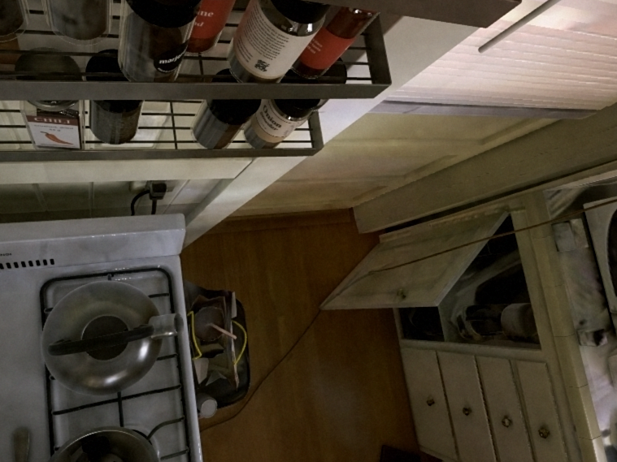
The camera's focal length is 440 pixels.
How far is point (373, 206) from me, looking through this camera (cm)? A rough figure will do. Write numbers in words. Two hundred four centimetres.
How far is the drawer at (430, 403) from me, looking through this camera (cm)? A rough figure will do. Write numbers in words. One hundred ninety-six centimetres.
How far is the silver kettle at (90, 333) from me, looking through this camera (cm)? A rough figure will do. Write numbers in words. Seventy-seven centimetres.
How far is point (566, 287) from me, looking through this camera (cm)? A rough figure will do. Write numbers in words. One hundred forty-two centimetres.
How far is point (393, 359) from me, looking through this camera (cm)? A rough figure will do. Write numbers in words. Two hundred fifteen centimetres.
How far is point (219, 173) from me, looking through this camera (cm)? A rough figure will do. Write numbers in words. Seventy-four centimetres.
